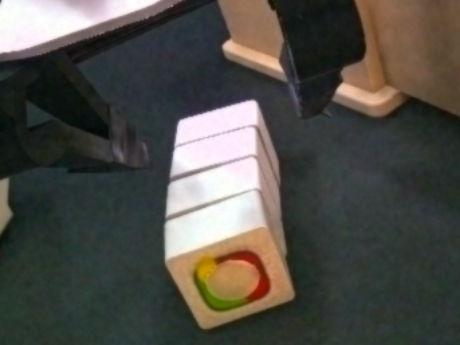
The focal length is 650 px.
width of the white toy block at pixel (217, 275)	38 millimetres
